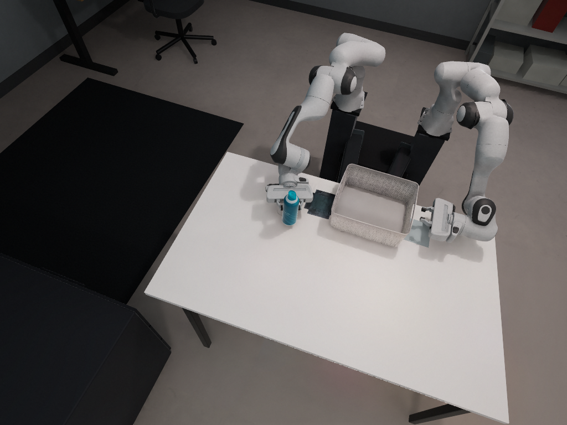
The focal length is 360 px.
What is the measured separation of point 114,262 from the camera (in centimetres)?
226.3

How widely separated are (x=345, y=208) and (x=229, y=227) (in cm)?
53.9

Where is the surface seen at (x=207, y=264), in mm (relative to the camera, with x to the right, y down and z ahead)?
(-312, 213, 1465)

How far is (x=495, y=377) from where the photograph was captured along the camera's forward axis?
126.5 cm

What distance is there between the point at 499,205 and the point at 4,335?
3.020 m

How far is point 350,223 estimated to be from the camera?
59.22 inches

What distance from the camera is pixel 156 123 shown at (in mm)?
2994

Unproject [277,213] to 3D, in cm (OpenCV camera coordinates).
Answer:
(-2.7, 0.6, 162.0)

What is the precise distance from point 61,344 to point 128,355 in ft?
0.843

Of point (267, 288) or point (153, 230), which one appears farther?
point (153, 230)

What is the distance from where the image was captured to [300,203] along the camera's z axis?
151.4cm

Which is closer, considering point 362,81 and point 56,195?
point 362,81

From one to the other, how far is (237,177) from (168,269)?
0.548 meters

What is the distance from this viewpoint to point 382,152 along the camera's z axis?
2294 millimetres

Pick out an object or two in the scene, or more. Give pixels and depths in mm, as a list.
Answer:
- gray basket (370, 212): 1641 mm

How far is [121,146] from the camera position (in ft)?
9.268

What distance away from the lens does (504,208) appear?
2647 millimetres

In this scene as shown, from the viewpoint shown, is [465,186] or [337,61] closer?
[337,61]
